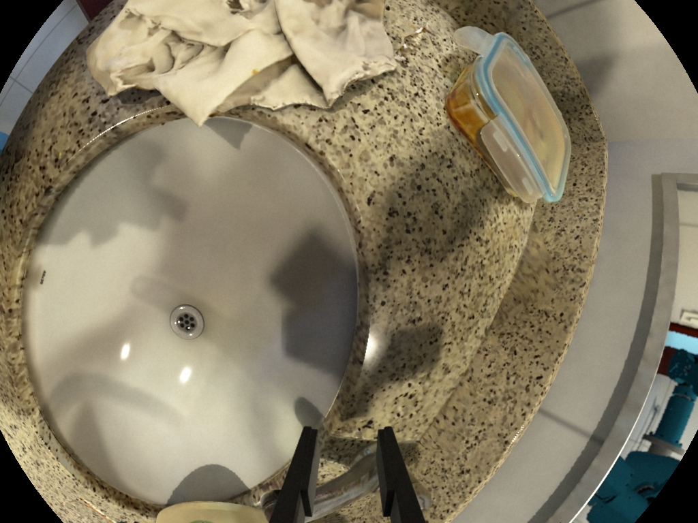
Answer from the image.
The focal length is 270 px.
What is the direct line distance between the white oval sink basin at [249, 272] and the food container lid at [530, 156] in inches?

It comes to 13.1in.

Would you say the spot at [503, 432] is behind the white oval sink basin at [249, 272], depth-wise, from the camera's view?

No

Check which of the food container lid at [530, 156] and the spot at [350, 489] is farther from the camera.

The food container lid at [530, 156] is the farther one.

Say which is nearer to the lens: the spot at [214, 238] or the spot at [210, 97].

Looks like the spot at [210, 97].

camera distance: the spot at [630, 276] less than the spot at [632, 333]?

No

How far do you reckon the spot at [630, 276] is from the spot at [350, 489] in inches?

That's roughly 13.6in.

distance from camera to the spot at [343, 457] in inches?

Its depth is about 9.2in.

